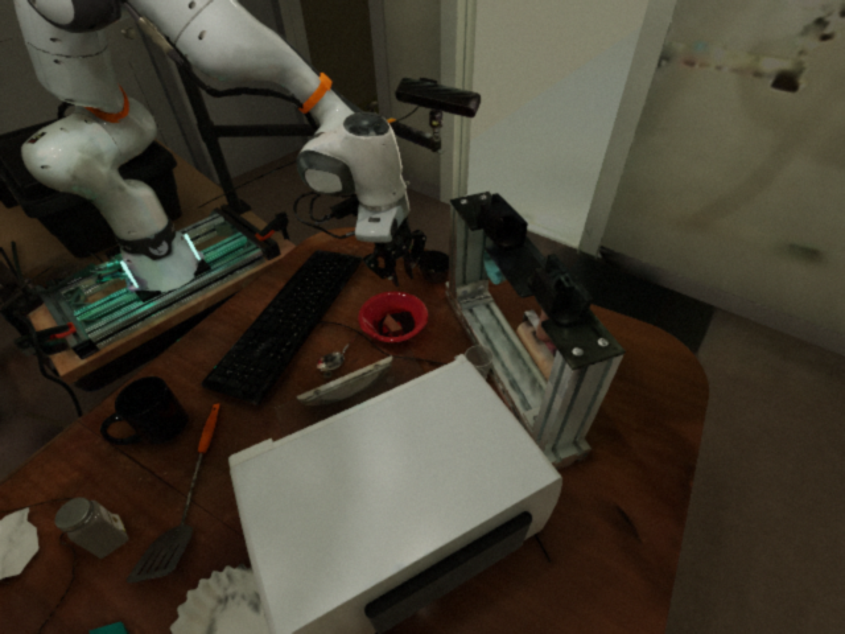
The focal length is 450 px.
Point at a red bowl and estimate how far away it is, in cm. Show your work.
Pixel: (372, 308)
Edge pixels: (358, 317), (427, 317)
Size in pixels = 427 - 358 = 69 px
True size ≈ 14.5 cm
Depth = focal length · true size / size in pixels = 450 · 14.5 / 69 = 94.6 cm
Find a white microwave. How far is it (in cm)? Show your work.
Pixel: (407, 510)
Edge pixels: (252, 568), (508, 408)
Size in pixels = √((508 - 252)² + (568 - 408)²) = 302 px
True size ≈ 35.1 cm
Depth = focal length · true size / size in pixels = 450 · 35.1 / 302 = 52.3 cm
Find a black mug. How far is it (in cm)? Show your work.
Pixel: (156, 398)
Edge pixels: (120, 391), (159, 443)
Size in pixels = √((159 - 120)² + (443 - 391)²) = 65 px
True size ≈ 11.4 cm
Depth = focal length · true size / size in pixels = 450 · 11.4 / 65 = 78.9 cm
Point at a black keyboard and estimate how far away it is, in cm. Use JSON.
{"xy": [296, 312], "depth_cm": 100.3}
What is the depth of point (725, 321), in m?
2.016
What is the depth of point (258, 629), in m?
0.608
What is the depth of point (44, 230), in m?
1.320
